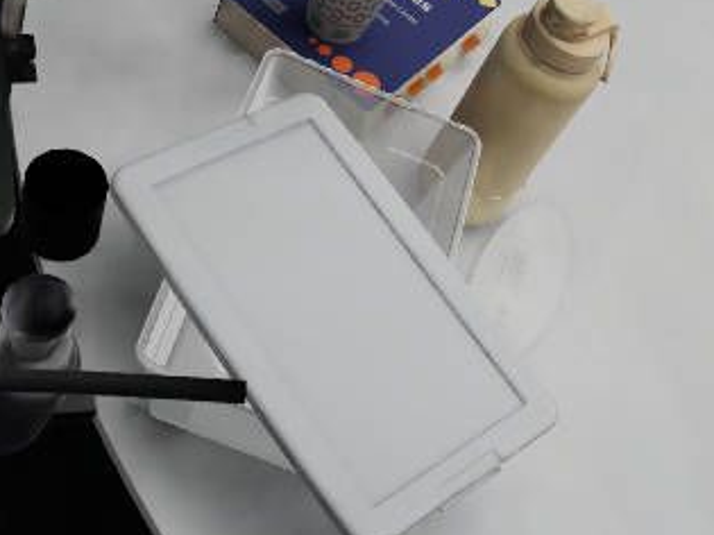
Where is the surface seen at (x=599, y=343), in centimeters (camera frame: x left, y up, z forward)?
(-22.2, -6.9, 109.0)

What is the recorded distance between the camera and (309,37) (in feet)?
3.636

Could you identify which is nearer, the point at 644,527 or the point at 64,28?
the point at 644,527

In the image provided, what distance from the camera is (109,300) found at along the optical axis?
95.5cm

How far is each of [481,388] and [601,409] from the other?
0.708 feet

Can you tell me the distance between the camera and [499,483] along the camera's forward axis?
3.225 feet

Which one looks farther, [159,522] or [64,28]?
[64,28]

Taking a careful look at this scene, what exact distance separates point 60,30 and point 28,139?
0.128 m

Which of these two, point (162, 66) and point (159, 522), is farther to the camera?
point (162, 66)

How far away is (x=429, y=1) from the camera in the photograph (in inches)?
46.61

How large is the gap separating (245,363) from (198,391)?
1.956 feet

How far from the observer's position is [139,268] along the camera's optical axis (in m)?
0.979

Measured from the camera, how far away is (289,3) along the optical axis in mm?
1124

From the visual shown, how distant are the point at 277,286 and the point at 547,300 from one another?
32.6 centimetres

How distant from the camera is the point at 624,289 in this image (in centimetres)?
113.3

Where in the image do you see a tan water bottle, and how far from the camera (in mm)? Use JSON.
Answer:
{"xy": [542, 98], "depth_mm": 956}

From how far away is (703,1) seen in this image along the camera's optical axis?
1.399 metres

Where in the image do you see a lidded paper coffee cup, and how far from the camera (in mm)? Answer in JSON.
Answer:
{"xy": [341, 19], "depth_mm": 1079}

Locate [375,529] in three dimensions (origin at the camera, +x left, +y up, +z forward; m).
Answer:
(-0.012, -0.174, 0.795)

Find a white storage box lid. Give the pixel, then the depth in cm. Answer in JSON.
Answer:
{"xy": [307, 332], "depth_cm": 85.8}
